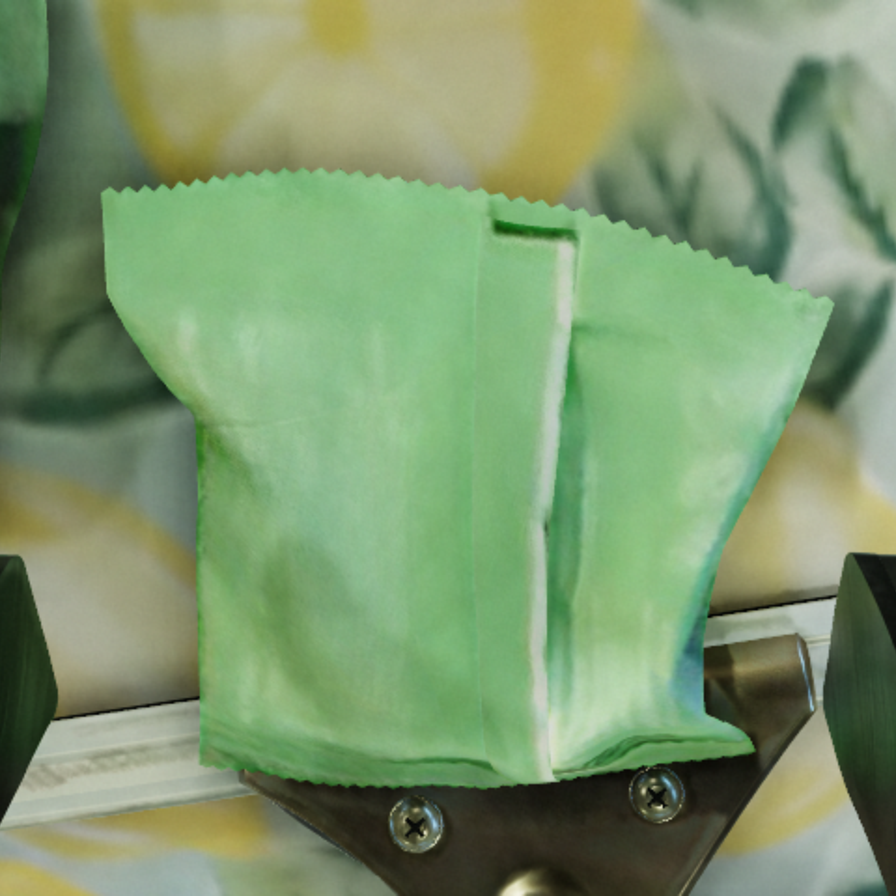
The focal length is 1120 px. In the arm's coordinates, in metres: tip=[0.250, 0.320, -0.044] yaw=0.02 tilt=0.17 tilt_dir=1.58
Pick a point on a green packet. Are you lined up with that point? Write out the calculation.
Green packet: at (469, 379)
Where the gripper would land: (453, 508)
Gap right in the picture ≈ 0.002 m
Gap up in the picture ≈ 0.016 m
Picture right, in the arm's axes = (cos(yaw), sin(yaw)) = (cos(0.02), sin(0.02)) = (1.000, 0.020)
Picture up, in the arm's axes = (-sin(yaw), cos(yaw)) = (-0.020, 1.000)
Move = gap right · picture right + gap up · picture up = 0.002 · (1.000, 0.020) + 0.016 · (-0.020, 1.000) = (0.002, 0.016) m
New position = tip + move = (0.250, 0.320) + (0.002, 0.016) = (0.252, 0.336) m
Length of the move = √(0.002² + 0.016²) = 0.016 m
Lined up (within 0.02 m)? 0.016 < 0.02, so yes
